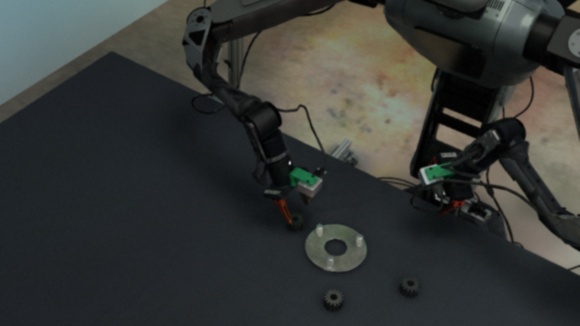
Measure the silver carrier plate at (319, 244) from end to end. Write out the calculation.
Real size: about 13.6 cm
Endpoints: (305, 249), (366, 249)
Size in pixels = 366 - 305 = 61 px
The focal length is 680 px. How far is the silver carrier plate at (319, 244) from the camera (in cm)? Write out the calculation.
Distance = focal length * real size / size in pixels = 680 * 13.6 / 61 = 151.6 cm
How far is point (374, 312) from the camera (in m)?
1.418
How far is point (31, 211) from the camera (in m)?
1.615
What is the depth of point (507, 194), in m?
2.895
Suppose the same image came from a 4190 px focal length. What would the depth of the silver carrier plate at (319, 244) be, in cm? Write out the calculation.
Distance = focal length * real size / size in pixels = 4190 * 13.6 / 61 = 934.2 cm
